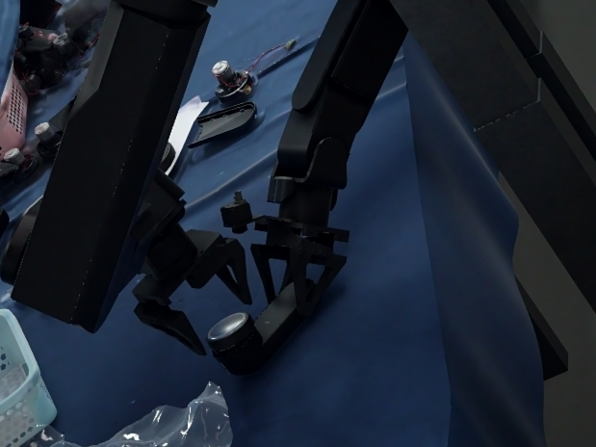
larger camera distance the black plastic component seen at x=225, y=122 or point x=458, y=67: the black plastic component seen at x=225, y=122
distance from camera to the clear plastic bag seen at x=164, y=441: 2.91 meters
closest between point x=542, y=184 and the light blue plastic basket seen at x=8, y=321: point x=542, y=184
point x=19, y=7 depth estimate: 4.02 meters
